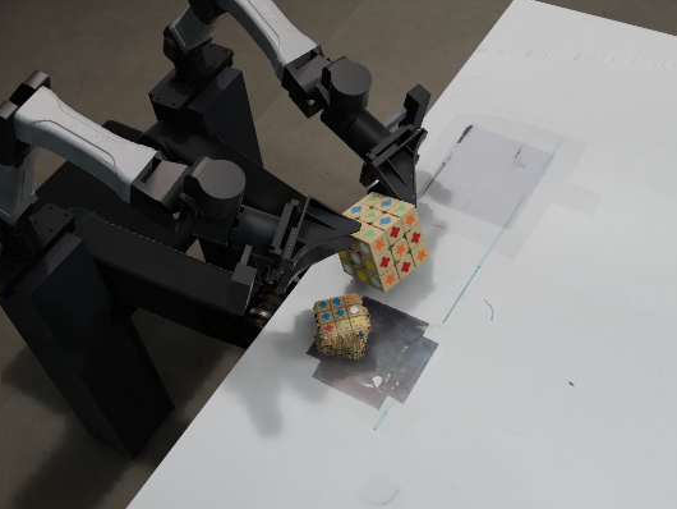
- real distance pixel x=118, y=508 to the bigger cube at x=382, y=243: 1.1 m.
- camera-to-bigger cube at x=382, y=243 distance: 1.1 m.
- estimated depth of pixel x=423, y=60: 2.7 m.
- pixel x=185, y=383 camera distance: 2.1 m.
- depth reading for pixel x=346, y=504: 1.0 m.
- nearer item, pixel x=215, y=446 vs pixel x=118, y=508: Pixel x=215, y=446.
- depth at pixel x=342, y=132: 1.2 m.
